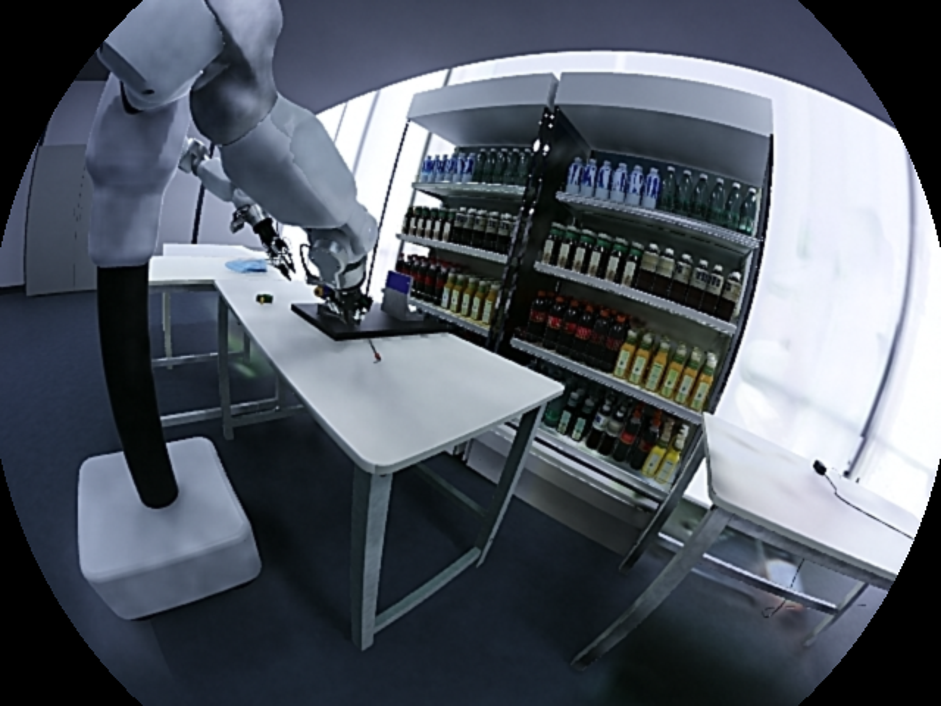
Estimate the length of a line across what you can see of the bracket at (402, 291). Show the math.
Actual size ≈ 14.0 cm
Edges: (402, 273), (402, 320)
Size in the image = 320 − 273 = 47 px
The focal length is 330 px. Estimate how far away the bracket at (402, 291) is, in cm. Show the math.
Depth = focal length × actual size ÷ size in the image = 330 × 14.0 ÷ 47 = 98.3 cm
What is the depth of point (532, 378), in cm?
81.6
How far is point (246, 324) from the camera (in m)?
0.677
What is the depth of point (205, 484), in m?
0.672
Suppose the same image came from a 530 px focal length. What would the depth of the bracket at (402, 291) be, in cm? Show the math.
Depth = focal length × actual size ÷ size in the image = 530 × 14.0 ÷ 47 = 157.9 cm
